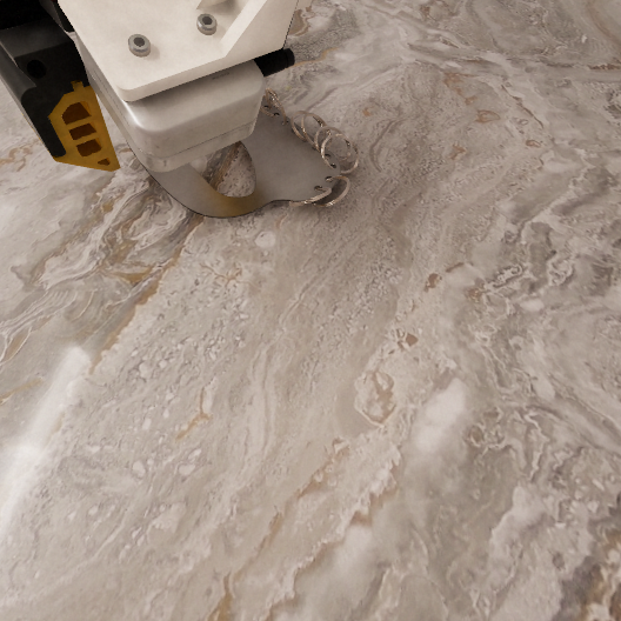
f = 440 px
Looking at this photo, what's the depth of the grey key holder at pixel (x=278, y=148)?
It's about 24.4 centimeters away.
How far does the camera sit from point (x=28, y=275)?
Looks like 20.3 centimeters.
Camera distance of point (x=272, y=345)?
Depth: 18.4 centimeters.
